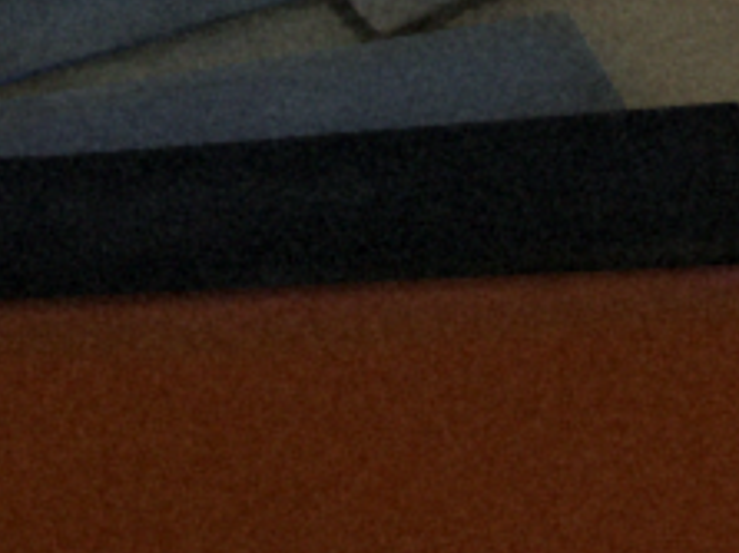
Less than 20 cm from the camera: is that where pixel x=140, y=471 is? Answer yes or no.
Yes
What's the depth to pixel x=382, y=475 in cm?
13.6
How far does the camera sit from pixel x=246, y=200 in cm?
17.4
